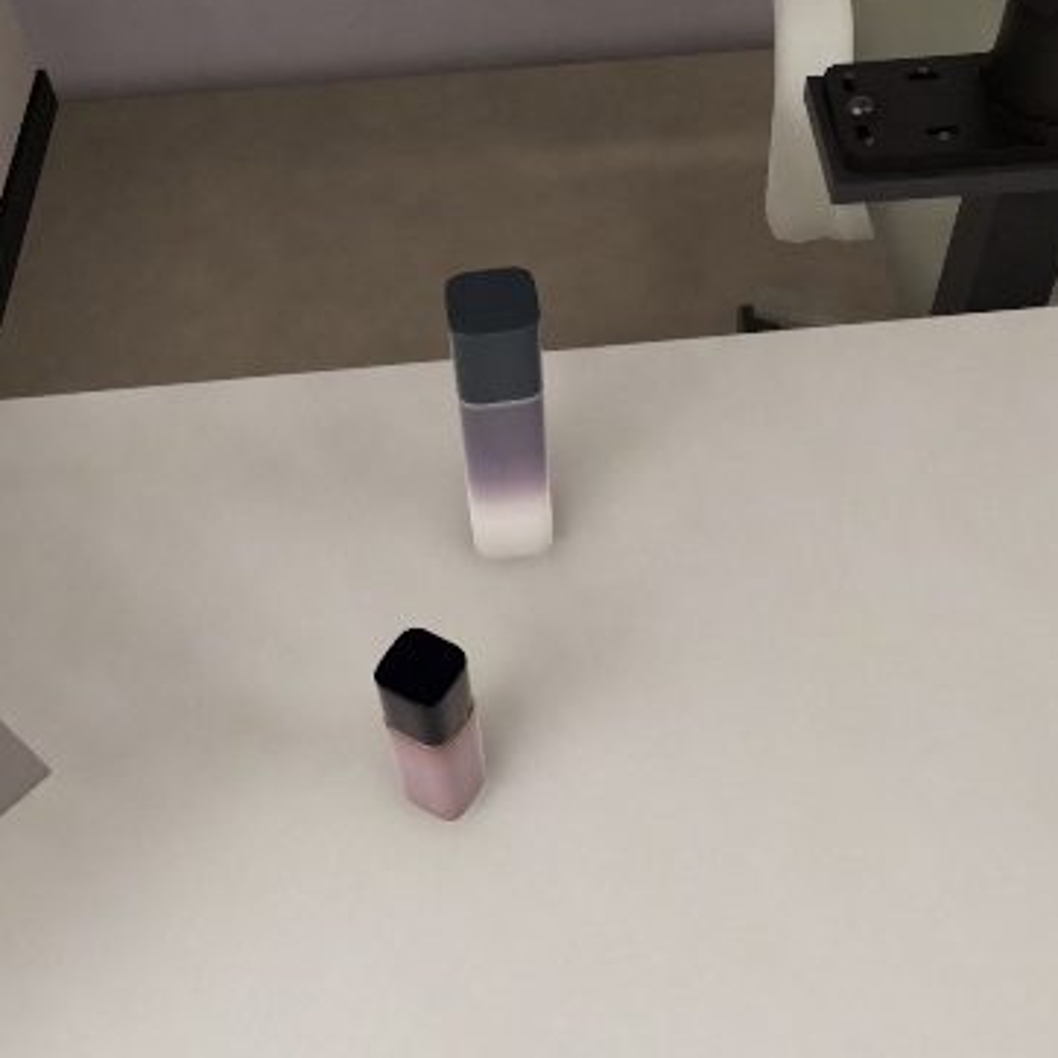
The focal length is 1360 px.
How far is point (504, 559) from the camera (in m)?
0.52
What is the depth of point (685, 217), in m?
1.71
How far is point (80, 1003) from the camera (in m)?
0.43
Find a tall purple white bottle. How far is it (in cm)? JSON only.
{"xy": [512, 442], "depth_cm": 46.4}
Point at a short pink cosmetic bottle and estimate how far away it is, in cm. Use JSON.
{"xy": [442, 773], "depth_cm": 42.6}
